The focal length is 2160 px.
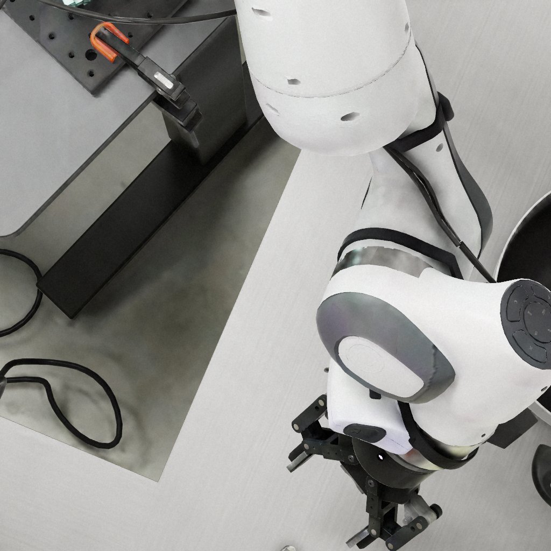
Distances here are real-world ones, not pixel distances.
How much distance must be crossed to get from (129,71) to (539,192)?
0.392m

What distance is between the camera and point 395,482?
1.701 m

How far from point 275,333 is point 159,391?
931 mm

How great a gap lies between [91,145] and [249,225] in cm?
94.8

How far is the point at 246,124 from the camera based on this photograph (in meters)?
2.855

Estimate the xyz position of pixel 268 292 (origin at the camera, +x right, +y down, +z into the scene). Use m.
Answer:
(-0.006, 0.015, 1.970)

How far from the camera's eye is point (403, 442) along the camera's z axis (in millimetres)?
1642

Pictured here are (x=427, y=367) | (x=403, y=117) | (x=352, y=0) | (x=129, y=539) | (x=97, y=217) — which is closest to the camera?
(x=352, y=0)

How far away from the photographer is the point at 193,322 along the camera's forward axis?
289.0cm

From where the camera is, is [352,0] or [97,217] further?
[97,217]

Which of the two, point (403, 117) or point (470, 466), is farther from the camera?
point (470, 466)

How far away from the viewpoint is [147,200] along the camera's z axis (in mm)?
2844

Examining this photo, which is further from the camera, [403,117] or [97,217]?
[97,217]

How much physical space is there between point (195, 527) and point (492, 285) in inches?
19.45

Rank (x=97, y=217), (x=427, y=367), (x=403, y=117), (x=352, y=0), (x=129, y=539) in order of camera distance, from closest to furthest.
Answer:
(x=352, y=0) < (x=403, y=117) < (x=427, y=367) < (x=129, y=539) < (x=97, y=217)

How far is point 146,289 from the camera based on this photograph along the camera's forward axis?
2.897 meters

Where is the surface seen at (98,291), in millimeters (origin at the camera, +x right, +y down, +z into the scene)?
(-232, 22, 2833)

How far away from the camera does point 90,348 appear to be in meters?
2.886

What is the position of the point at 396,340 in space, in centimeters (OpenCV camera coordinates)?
(8.7, 4.6, 154.7)

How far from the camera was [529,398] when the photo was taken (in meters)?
1.574

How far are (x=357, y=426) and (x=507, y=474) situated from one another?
34.7 cm

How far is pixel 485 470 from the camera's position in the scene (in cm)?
194.3

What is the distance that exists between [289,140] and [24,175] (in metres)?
0.591
